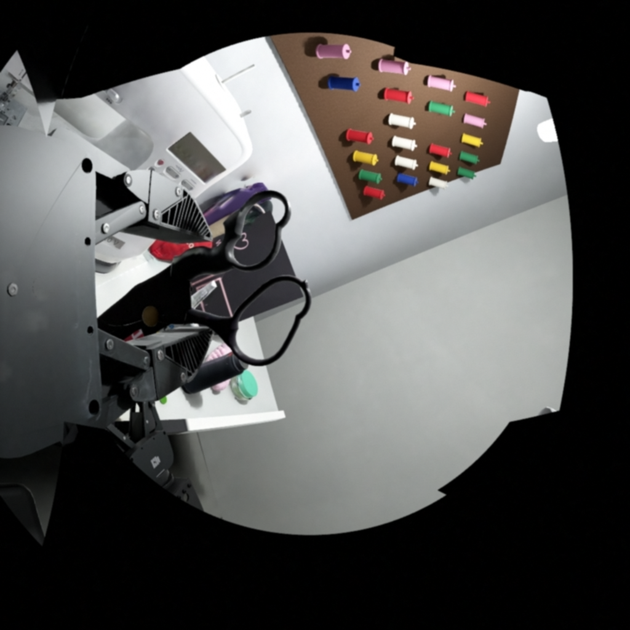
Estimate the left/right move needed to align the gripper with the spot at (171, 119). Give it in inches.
Left by 3.6 inches
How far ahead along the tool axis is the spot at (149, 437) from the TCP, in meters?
0.092 meters
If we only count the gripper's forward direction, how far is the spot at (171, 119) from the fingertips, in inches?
3.5 inches
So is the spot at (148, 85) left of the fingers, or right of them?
Left
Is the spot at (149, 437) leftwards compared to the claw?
Yes
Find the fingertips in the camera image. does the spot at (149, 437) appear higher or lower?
Lower
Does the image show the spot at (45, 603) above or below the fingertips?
Below
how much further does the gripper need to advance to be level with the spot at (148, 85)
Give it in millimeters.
39 millimeters
